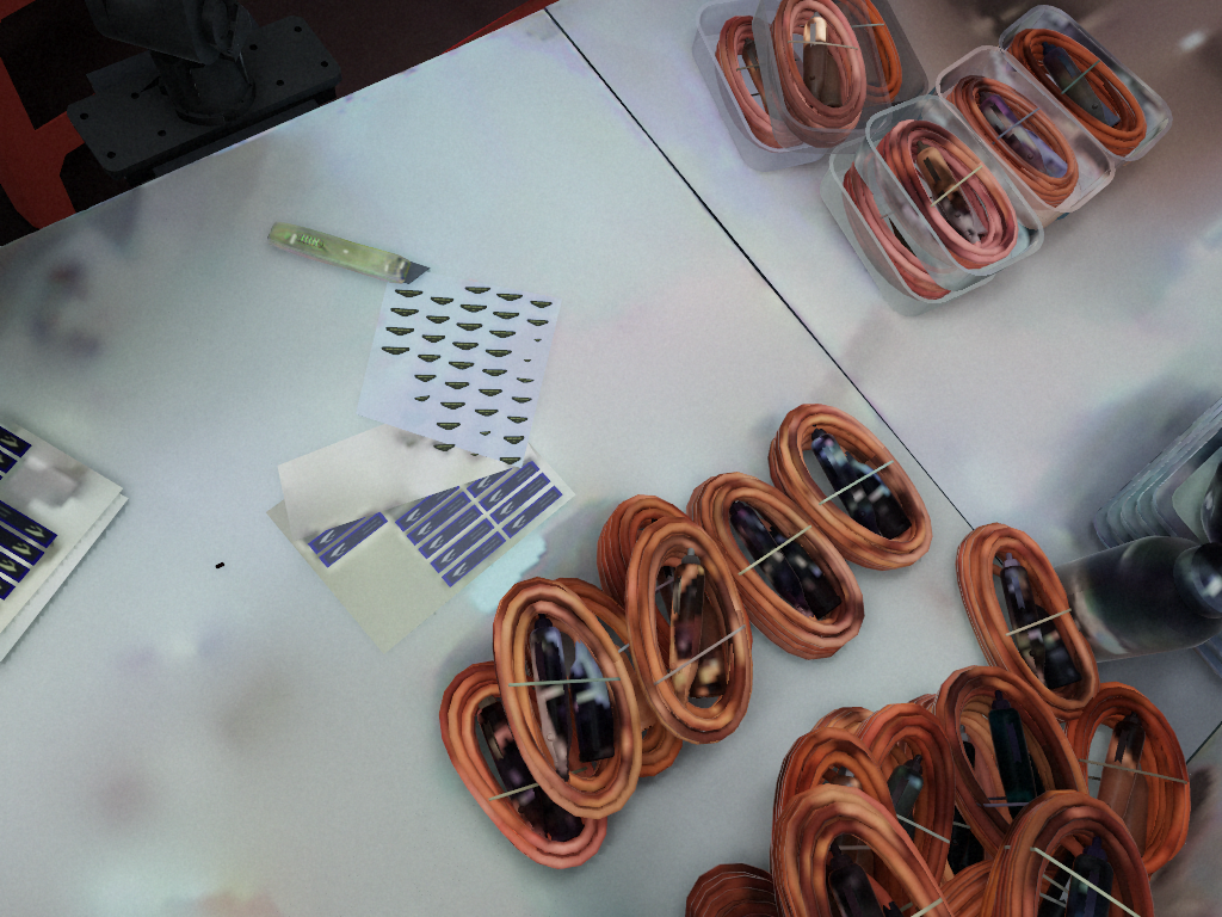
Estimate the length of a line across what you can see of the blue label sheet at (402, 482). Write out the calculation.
Real size: about 13.5 cm
Edge pixels: (361, 432), (479, 574)
Size in pixels = sqrt((479 - 361)^2 + (574 - 432)^2) = 185 px
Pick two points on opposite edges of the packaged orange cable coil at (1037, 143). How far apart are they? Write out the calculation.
Real size: about 16.6 cm
Edge pixels: (964, 56), (1086, 201)
Size in pixels = sqrt((1086 - 964)^2 + (201 - 56)^2) = 189 px
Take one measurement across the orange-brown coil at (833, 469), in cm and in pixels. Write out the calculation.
Real size: about 14.3 cm
Edge pixels: (784, 418), (919, 558)
Size in pixels = sqrt((919 - 784)^2 + (558 - 418)^2) = 194 px
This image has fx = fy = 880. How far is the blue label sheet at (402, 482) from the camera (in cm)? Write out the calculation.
Depth = focal length * real size / size in pixels = 880 * 13.5 / 185 = 64.2 cm
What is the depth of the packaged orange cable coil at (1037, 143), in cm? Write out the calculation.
Depth = focal length * real size / size in pixels = 880 * 16.6 / 189 = 77.3 cm
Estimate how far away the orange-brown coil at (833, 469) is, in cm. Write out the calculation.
Depth = focal length * real size / size in pixels = 880 * 14.3 / 194 = 64.9 cm
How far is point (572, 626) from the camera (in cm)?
55.0
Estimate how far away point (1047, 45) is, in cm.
80.9
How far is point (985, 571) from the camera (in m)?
0.66
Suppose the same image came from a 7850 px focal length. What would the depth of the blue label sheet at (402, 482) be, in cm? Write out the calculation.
Depth = focal length * real size / size in pixels = 7850 * 13.5 / 185 = 572.8 cm
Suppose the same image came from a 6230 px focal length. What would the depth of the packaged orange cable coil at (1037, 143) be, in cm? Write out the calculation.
Depth = focal length * real size / size in pixels = 6230 * 16.6 / 189 = 547.2 cm
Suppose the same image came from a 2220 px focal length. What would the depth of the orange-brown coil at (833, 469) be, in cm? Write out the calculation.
Depth = focal length * real size / size in pixels = 2220 * 14.3 / 194 = 163.6 cm
